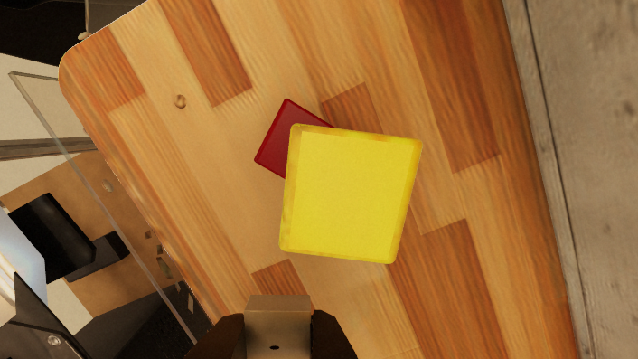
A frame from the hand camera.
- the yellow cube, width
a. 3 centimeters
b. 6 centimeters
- a.
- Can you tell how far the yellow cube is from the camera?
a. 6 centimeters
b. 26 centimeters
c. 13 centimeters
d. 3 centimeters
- a.
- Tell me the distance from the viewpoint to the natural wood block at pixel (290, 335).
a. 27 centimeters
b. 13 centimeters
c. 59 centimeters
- b.
